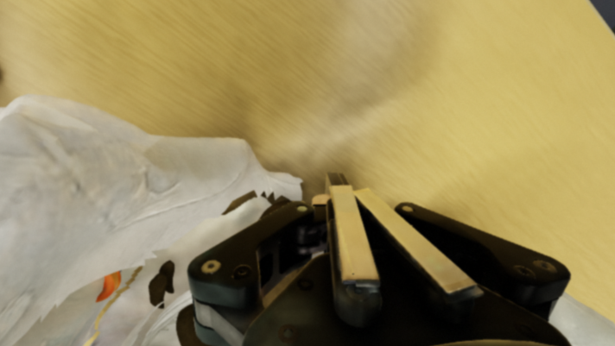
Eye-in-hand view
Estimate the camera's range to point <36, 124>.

approximately 2.9 inches

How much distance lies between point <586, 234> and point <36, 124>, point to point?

approximately 16.1 inches

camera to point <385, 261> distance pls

approximately 3.7 inches

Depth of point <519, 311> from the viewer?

approximately 3.1 inches

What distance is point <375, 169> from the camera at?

approximately 8.8 inches

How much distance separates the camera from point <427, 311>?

approximately 3.0 inches

